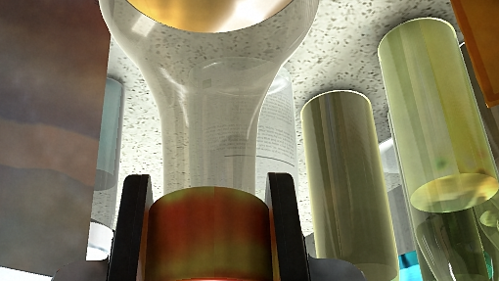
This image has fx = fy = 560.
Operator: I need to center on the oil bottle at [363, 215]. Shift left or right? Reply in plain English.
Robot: Right!
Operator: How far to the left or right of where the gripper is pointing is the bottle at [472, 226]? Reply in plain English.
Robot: For the bottle at [472, 226]: 157 millimetres right.
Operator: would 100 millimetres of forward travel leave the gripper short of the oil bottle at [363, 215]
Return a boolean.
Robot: true
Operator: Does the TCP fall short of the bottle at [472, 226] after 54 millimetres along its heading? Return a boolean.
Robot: true
